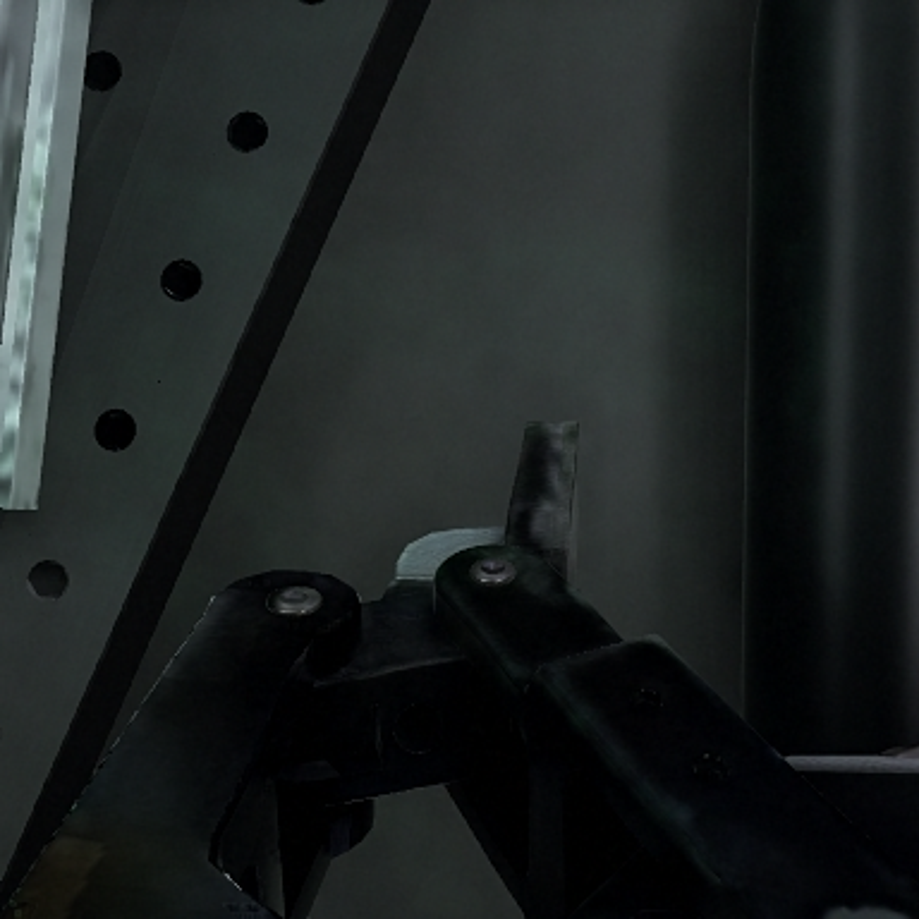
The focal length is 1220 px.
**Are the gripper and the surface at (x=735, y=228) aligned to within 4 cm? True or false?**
true

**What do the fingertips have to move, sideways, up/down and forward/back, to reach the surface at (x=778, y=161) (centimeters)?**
0.5 cm left, 4.1 cm up, 1.7 cm forward

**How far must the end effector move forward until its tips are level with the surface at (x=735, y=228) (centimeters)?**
4.3 cm

